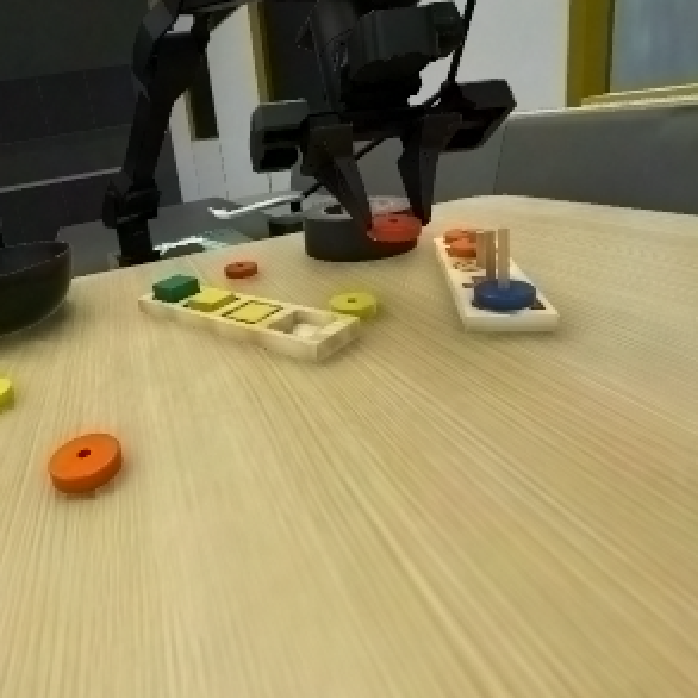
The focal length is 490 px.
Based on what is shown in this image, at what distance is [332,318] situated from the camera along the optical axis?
377 millimetres

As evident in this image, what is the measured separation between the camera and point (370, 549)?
8.32 inches

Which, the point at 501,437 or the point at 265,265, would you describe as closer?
the point at 501,437

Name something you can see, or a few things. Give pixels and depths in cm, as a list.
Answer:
- wooden slotted tray [291,322]: 38.9 cm
- wooden peg stand [546,318]: 36.9 cm
- black bowl [20,277]: 36.7 cm

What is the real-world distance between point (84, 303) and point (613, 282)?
0.478 m

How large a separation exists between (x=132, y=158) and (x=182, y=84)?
147mm

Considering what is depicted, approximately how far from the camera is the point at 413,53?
30.3 cm

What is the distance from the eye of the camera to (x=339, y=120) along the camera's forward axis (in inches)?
13.50

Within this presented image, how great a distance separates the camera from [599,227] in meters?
0.593

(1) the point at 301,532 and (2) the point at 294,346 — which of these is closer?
(1) the point at 301,532

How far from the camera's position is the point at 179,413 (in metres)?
0.289

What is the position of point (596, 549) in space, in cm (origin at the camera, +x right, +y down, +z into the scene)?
(7.4, 6.1, 21.9)

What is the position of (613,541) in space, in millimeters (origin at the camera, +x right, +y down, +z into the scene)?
(81, 59, 222)

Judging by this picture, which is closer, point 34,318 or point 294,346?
point 294,346

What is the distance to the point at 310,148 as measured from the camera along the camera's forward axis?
1.129ft

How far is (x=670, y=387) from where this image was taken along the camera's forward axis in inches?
12.33

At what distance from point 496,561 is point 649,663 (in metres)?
0.042

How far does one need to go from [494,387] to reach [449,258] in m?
0.206
